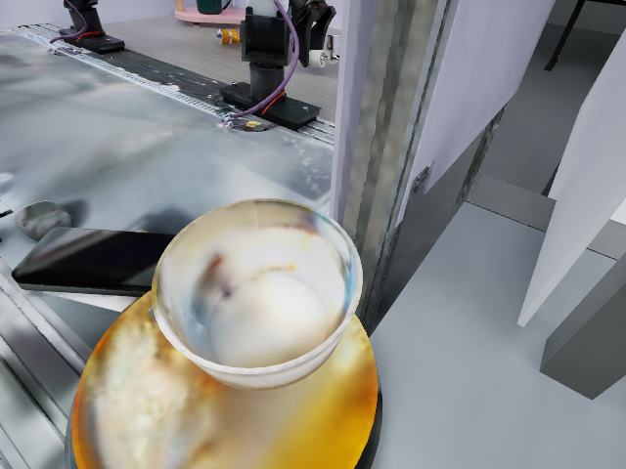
the white container @ (x=290, y=311) depth - 29 cm
range to pixel (x=255, y=134) - 60 cm
spatial distance the phone @ (x=136, y=253) to the white container @ (x=290, y=311) - 17 cm
camera-to-phone @ (x=136, y=253) distance - 34 cm
